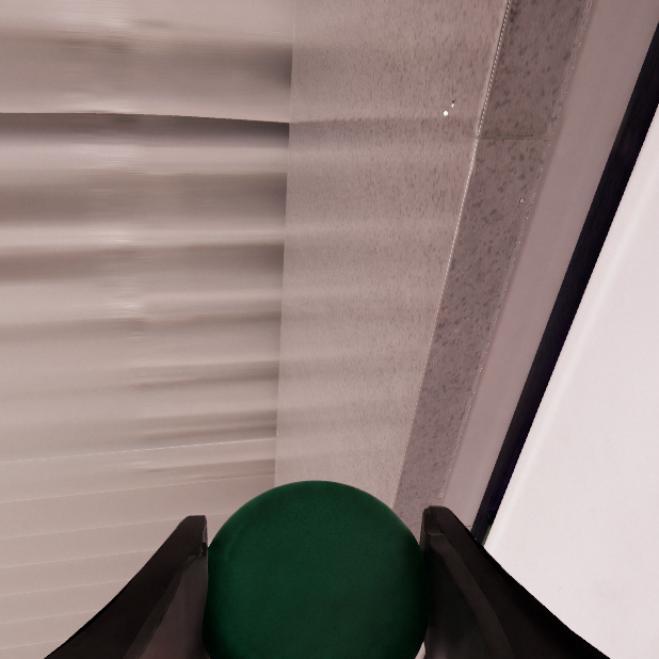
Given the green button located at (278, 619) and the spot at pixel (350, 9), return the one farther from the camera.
the spot at pixel (350, 9)

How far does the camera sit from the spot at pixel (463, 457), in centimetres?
50.6 centimetres

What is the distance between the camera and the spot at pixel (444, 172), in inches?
14.0 inches

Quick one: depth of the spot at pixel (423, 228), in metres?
0.394 metres

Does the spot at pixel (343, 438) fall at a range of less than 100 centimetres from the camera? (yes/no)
yes

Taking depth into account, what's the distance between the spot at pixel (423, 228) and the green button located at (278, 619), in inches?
12.6 inches

